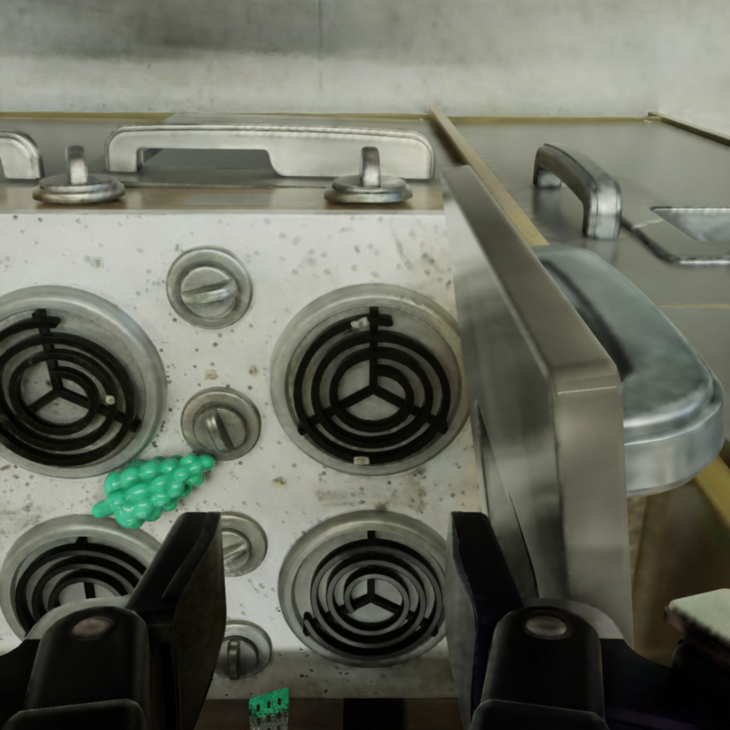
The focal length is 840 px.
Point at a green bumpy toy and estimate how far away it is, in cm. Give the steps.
Pixel: (137, 487)
Opposite edges: (94, 516), (211, 456)
Apparent span = sqrt((211 - 94)^2 + (516 - 456)^2) = 131 px
True span ≈ 8.7 cm
Depth = focal length * true span / apparent span = 840 * 8.7 / 131 = 55.8 cm
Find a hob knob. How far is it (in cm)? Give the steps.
Pixel: (203, 284)
Opposite edges: (183, 278), (236, 304)
Apparent span = sqrt((236 - 183)^2 + (304 - 278)^2) = 59 px
True span ≈ 3.6 cm
Depth = focal length * true span / apparent span = 840 * 3.6 / 59 = 51.3 cm
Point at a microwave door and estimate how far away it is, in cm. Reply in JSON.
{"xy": [542, 398], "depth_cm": 11.4}
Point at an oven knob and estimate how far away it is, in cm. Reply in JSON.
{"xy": [370, 182], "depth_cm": 52.9}
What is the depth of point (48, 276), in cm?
52.0
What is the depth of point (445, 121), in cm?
88.8
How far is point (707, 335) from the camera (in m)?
0.30
